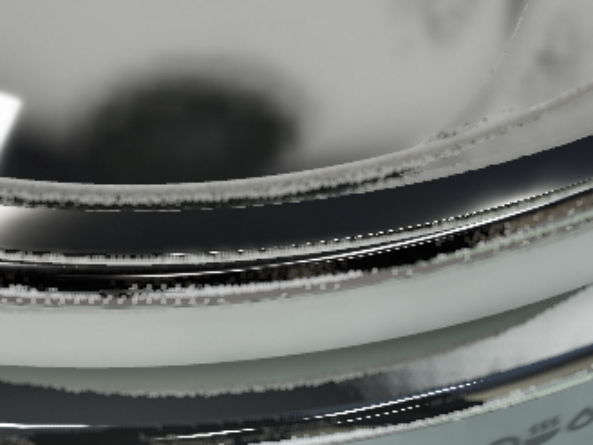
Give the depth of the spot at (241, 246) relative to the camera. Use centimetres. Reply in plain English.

14.8 cm.

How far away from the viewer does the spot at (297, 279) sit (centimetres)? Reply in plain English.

Roughly 15.3 cm.

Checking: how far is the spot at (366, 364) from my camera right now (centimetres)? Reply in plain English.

The spot at (366, 364) sits about 16.5 cm away.

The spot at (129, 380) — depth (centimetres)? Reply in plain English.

I'd estimate 16.4 cm.

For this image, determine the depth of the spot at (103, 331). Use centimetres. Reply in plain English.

Close to 15.8 cm.

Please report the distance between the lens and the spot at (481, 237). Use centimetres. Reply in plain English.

Around 15.5 cm.

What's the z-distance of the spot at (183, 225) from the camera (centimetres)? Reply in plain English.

The spot at (183, 225) sits about 14.7 cm away.

